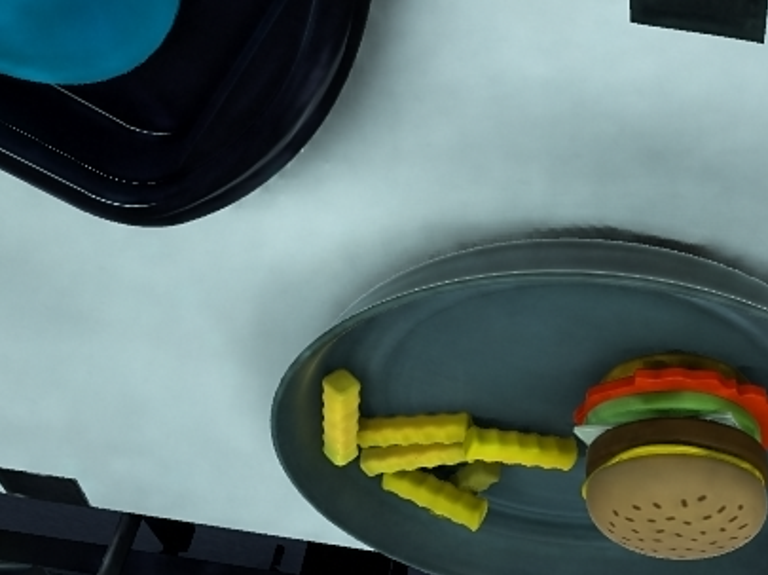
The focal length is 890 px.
1. Which way must you shift to be aligned with the toy hamburger: left or right?
right
2. With 400 mm more along my pointing direction, would I still be short of the toy hamburger? (yes/no)
No.
3. Please find the distance between the point at column 330, row 295 and the gripper's fingertips. (Unit: mm) Just the number.
259
